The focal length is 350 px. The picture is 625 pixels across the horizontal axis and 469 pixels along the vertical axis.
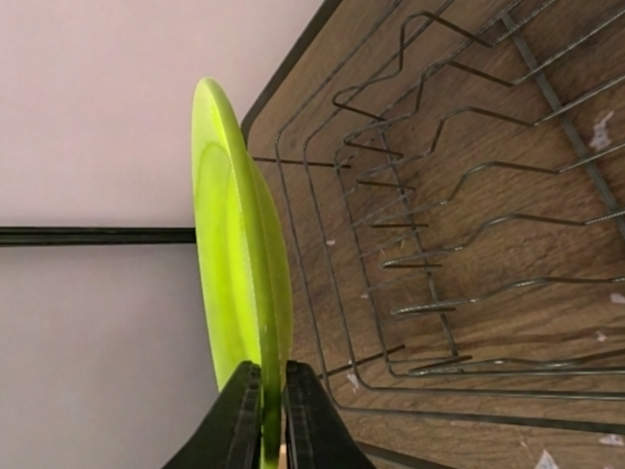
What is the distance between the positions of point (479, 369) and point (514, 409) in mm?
28

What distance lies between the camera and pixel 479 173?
264 millimetres

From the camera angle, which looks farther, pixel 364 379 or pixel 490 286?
pixel 364 379

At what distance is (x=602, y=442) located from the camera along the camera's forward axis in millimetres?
218

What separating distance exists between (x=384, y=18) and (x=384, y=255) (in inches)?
7.45

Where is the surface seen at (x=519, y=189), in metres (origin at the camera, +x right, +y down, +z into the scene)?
(0.128, -0.030, 0.245)

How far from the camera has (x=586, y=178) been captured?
0.218 m

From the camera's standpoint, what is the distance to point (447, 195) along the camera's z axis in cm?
28.3

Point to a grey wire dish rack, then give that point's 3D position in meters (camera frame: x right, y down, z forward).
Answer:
[608,429], at (0.104, 0.069, 0.147)

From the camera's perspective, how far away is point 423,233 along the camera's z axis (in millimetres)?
300

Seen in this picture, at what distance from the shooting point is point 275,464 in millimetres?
86

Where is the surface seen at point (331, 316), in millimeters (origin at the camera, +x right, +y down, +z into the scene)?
(16, 87, 392)

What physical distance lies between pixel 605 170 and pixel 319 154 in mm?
250

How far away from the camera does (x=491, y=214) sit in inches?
10.17

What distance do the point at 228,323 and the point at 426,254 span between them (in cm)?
11.6

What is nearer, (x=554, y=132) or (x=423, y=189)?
(x=554, y=132)

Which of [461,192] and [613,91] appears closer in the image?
[613,91]

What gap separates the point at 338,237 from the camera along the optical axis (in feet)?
1.247
